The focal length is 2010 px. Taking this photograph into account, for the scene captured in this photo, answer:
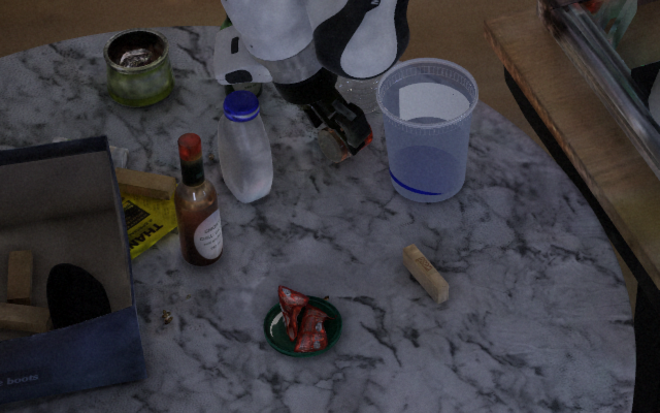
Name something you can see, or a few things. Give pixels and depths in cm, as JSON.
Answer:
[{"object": "translucent plastic cup", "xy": [430, 107], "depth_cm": 236.9}, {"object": "red sachet", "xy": [309, 331], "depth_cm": 219.9}, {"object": "open green can", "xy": [139, 83], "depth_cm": 246.6}, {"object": "wooden block", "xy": [432, 284], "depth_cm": 223.0}, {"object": "green lid", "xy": [279, 343], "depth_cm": 220.4}, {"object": "white bottle", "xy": [244, 141], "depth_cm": 229.4}]

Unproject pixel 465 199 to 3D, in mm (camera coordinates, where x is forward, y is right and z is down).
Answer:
(2357, 159, -8)

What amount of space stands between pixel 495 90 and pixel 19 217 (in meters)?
1.45

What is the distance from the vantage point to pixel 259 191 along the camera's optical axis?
2.35 metres

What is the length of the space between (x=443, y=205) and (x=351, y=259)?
137 millimetres

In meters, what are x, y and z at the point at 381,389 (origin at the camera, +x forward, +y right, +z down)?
(2.157, 0.055, 0.196)

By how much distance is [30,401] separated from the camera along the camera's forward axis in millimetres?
2163

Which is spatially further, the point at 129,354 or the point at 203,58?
the point at 203,58

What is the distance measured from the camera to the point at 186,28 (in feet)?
8.53

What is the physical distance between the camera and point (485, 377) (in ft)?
7.10

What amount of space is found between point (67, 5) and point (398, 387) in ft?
6.09

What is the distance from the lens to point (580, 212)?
2.34 m

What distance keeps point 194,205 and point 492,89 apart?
1473mm

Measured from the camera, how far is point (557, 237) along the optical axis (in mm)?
2308

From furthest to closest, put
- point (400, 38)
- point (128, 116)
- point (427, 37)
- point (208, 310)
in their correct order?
point (427, 37) → point (128, 116) → point (208, 310) → point (400, 38)

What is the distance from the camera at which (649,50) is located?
2.46 m

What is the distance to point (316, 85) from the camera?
2.25m

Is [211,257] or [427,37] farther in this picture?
[427,37]
